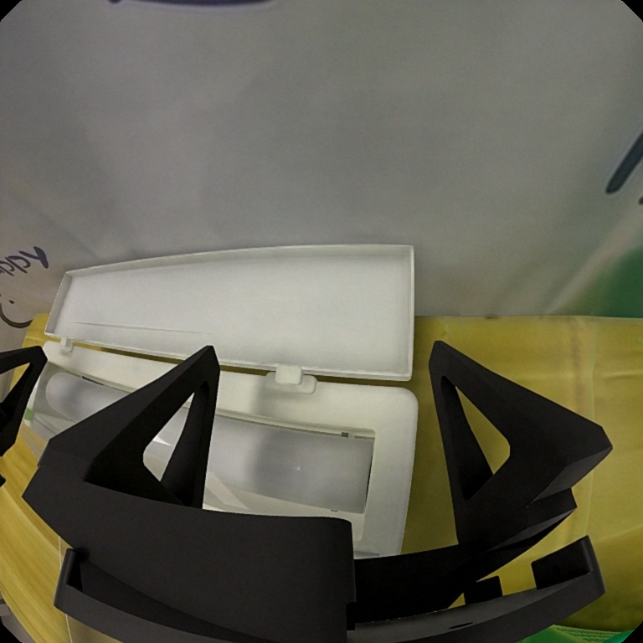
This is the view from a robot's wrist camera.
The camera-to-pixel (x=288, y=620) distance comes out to 1 in.
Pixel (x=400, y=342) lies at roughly 6 in from the camera.
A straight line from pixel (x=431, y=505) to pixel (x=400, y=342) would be 5 in long.
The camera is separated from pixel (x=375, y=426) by 5 in.
